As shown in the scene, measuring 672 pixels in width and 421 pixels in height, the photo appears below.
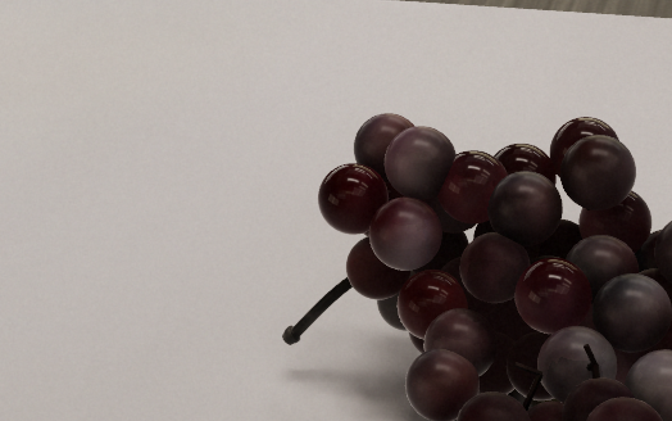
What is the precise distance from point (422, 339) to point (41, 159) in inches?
8.41

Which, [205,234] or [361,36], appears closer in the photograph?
[205,234]

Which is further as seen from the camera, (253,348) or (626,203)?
(253,348)

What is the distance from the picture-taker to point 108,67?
55.4 centimetres

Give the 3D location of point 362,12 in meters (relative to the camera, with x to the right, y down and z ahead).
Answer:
(0.013, -0.097, 0.593)

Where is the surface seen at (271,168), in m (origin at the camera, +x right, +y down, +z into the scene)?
(-0.025, -0.016, 0.463)

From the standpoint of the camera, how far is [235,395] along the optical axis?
1.139 feet

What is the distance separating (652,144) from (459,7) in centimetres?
16.2

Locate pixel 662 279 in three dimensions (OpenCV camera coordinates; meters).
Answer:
(0.082, 0.017, 0.299)

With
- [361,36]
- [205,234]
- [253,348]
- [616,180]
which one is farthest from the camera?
[361,36]

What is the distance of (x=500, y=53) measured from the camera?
542 millimetres

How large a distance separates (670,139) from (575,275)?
0.191 m

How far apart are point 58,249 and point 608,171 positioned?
20.9cm

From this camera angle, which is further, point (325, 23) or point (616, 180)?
point (325, 23)

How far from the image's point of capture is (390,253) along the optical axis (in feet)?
1.005

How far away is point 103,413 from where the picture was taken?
34.4cm

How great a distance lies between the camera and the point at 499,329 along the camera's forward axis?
326 millimetres

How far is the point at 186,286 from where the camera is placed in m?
0.397

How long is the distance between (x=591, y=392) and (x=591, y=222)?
0.058 meters

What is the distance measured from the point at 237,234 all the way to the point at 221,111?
0.100 metres

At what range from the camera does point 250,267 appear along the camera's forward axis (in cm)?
40.5

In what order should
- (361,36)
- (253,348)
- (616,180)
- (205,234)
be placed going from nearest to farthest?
(616,180) < (253,348) < (205,234) < (361,36)

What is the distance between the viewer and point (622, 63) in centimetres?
52.5
